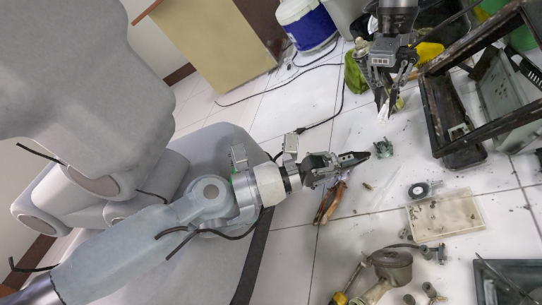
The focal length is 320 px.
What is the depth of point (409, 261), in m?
0.553
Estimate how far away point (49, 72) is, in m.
0.442
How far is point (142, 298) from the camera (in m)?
0.590
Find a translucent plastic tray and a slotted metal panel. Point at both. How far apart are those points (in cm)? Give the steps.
Translucent plastic tray: pixel (452, 205), depth: about 62.8 cm
Slotted metal panel: pixel (502, 89), depth: about 67.6 cm
Offset across the image: about 26.9 cm
Depth offset = 67.6 - 62.8 = 4.8 cm
Total distance = sqrt(offset across the image^2 + depth offset^2) = sqrt(26.9^2 + 4.8^2) = 27.3 cm
